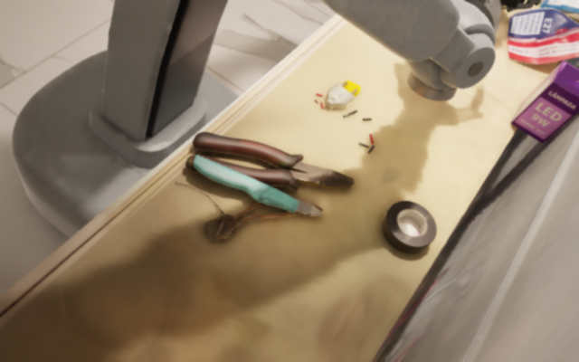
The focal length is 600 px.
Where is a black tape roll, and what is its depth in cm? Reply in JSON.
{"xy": [404, 216], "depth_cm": 77.0}
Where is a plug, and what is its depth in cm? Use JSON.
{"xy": [340, 95], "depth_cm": 85.6}
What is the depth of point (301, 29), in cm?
222.2
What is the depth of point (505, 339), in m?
0.50
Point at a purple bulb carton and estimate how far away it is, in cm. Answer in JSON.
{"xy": [543, 107], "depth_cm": 86.7}
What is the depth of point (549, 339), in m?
0.41
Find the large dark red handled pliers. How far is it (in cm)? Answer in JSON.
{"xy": [303, 173], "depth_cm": 76.4}
